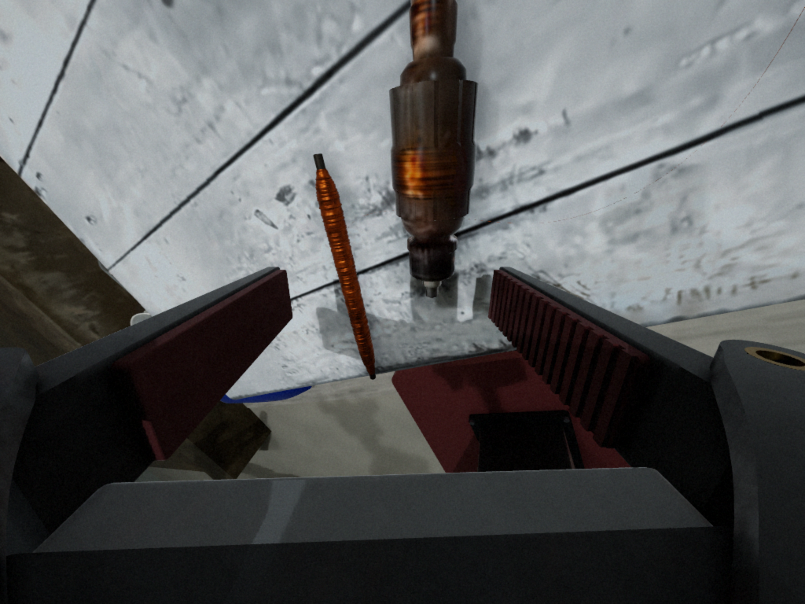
1. What's the distance between the gripper's fingertips and point 509,369, in cm? Just the number.
43.9
2. Is point 359,333 on the gripper's right or left side?
left
3. In gripper-forward terms, how far away is point 359,333 from the tips, in cm? Just the number.
5.0
